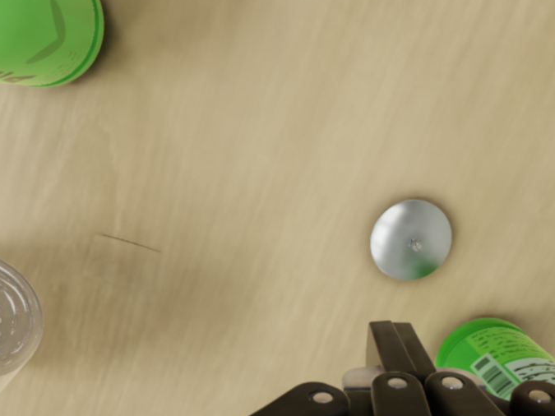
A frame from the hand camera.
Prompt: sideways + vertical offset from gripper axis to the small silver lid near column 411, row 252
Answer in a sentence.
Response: Move the gripper 4.3 cm to the right and 1.2 cm down.

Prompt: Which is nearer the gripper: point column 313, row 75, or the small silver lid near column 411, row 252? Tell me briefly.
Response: Closest is the small silver lid near column 411, row 252.

